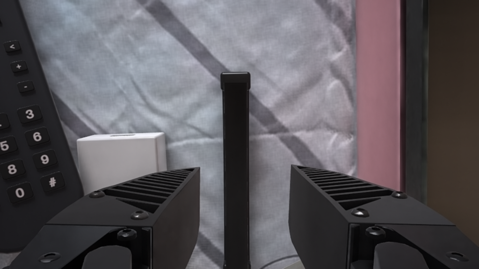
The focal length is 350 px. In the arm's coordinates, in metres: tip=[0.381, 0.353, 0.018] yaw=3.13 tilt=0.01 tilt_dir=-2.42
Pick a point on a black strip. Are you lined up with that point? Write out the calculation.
Black strip: pixel (235, 152)
Going straight down, the gripper lands at: (243, 176)
Offset right in the picture ≈ -0.003 m
Offset up in the picture ≈ 0.012 m
Picture right, in the arm's axes = (cos(yaw), sin(yaw)) = (cos(3.13), sin(3.13)) = (-1.000, 0.012)
Picture up, in the arm's axes = (-sin(yaw), cos(yaw)) = (-0.012, -1.000)
Move = offset right × picture right + offset up × picture up = -0.003 × (-1.000, 0.012) + 0.012 × (-0.012, -1.000) = (0.003, -0.012) m
Goal = tip + move = (0.381, 0.353) + (0.003, -0.012) = (0.384, 0.341) m
Distance to move = √(0.003² + (-0.012)²) = 0.012 m
Lined up (within 0.02 m)? 0.012 < 0.02, so yes
